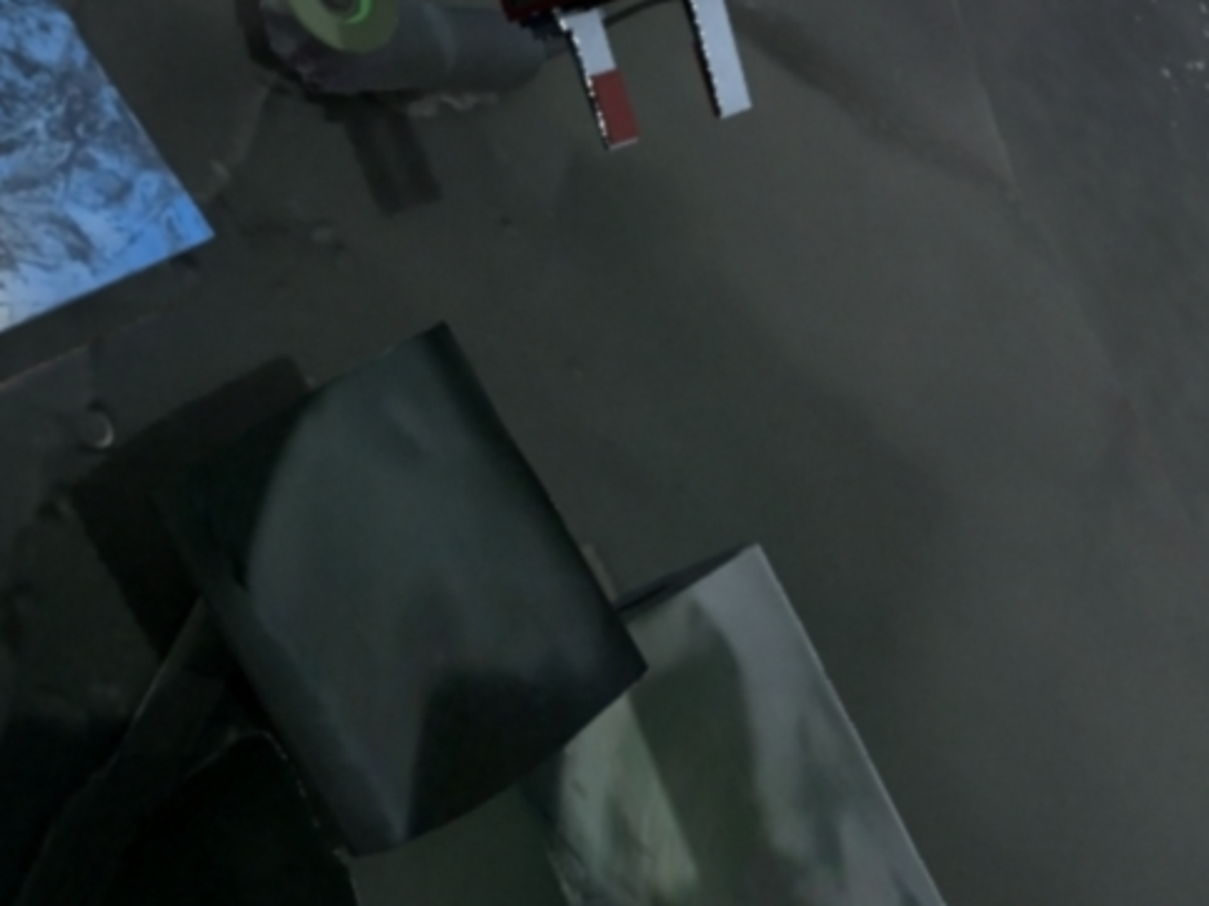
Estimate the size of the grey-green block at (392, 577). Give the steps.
Real size ≈ 22.4 cm
Edge pixels: (291, 403), (513, 784)
Size in the image = √((513 - 291)² + (784 - 403)²) = 441 px
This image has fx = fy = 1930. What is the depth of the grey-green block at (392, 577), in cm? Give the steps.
Depth = focal length · real size / size in the image = 1930 · 22.4 / 441 = 98.0 cm
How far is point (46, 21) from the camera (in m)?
1.284
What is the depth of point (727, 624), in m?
1.110
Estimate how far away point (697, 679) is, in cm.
109.8
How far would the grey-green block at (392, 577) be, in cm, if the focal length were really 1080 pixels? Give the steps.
Depth = focal length · real size / size in the image = 1080 · 22.4 / 441 = 54.9 cm
